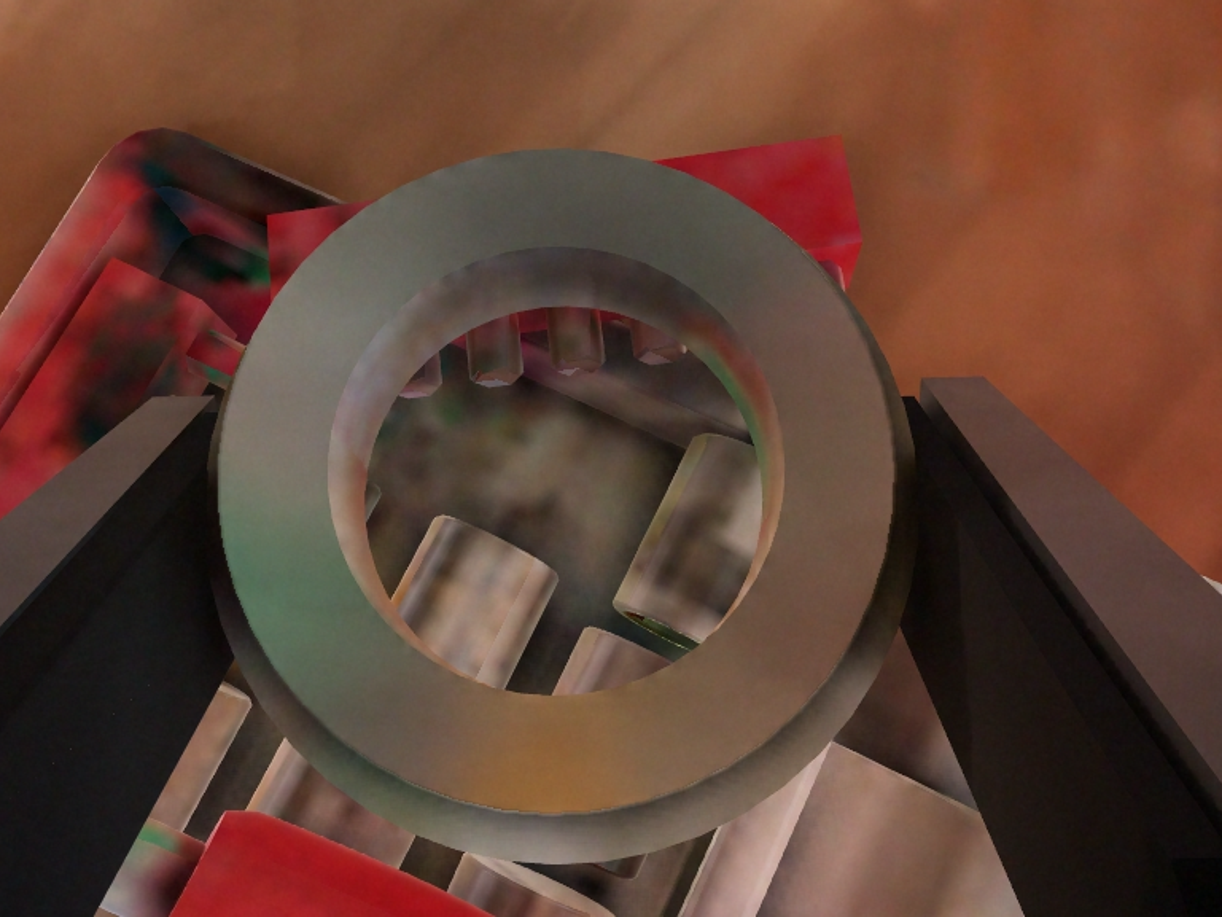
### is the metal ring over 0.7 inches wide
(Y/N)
Y

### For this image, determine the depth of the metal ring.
2.4 inches

